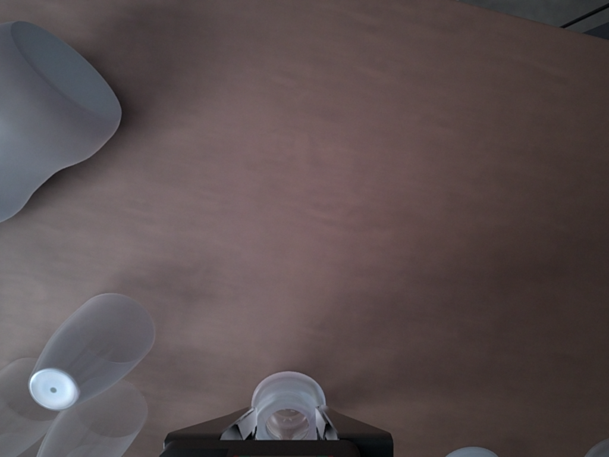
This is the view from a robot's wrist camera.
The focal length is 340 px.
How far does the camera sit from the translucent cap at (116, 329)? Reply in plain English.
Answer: Somewhere near 6.7 inches.
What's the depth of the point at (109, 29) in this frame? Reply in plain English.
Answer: 6.3 inches or so.
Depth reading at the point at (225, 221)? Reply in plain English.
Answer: The camera is 7.1 inches from the point at (225, 221).
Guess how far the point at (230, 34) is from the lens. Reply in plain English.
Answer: It's roughly 6.3 inches from the lens.
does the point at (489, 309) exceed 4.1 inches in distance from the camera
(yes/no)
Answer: Yes
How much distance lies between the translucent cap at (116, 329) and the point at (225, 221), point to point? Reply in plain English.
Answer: They're about 3.0 inches apart.
